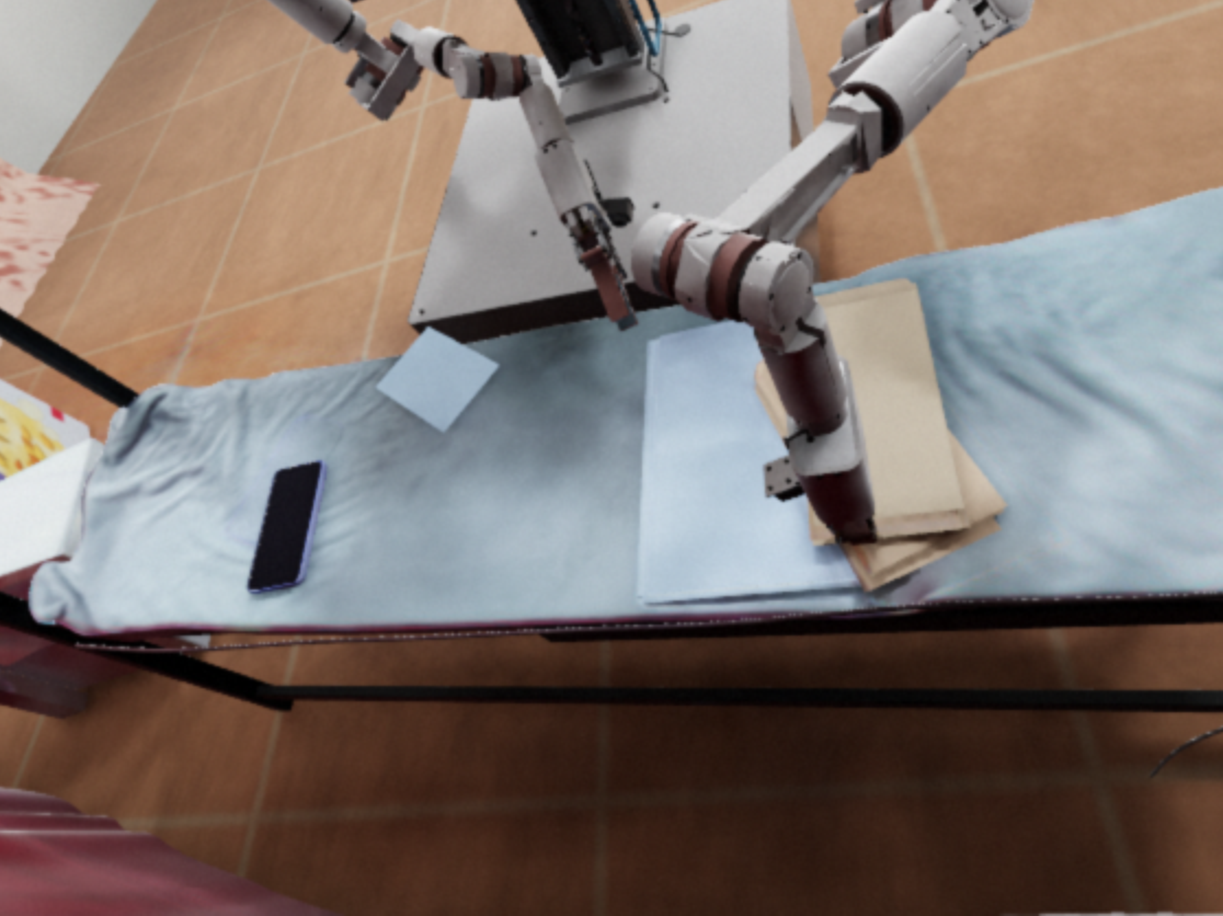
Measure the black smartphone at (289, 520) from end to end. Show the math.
Physical size: about 16.0 cm
Opposite edges: (273, 591), (302, 464)
Size in the image = sqrt((302 - 273)^2 + (591 - 464)^2) = 130 px
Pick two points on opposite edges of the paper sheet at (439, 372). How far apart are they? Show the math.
Physical size: about 10.3 cm
Opposite edges: (409, 409), (462, 346)
Size in the image = sqrt((462 - 409)^2 + (409 - 346)^2) = 82 px
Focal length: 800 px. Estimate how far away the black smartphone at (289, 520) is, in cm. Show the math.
Distance = focal length * physical size / size in the image = 800 * 16.0 / 130 = 98.5 cm
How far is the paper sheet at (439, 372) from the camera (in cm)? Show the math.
Distance = focal length * physical size / size in the image = 800 * 10.3 / 82 = 100.5 cm
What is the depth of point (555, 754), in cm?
115.3
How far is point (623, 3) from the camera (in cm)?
115.1
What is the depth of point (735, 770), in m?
1.05
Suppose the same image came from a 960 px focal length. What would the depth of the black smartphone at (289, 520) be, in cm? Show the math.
Distance = focal length * physical size / size in the image = 960 * 16.0 / 130 = 118.2 cm
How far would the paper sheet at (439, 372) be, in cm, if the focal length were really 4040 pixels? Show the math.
Distance = focal length * physical size / size in the image = 4040 * 10.3 / 82 = 507.5 cm
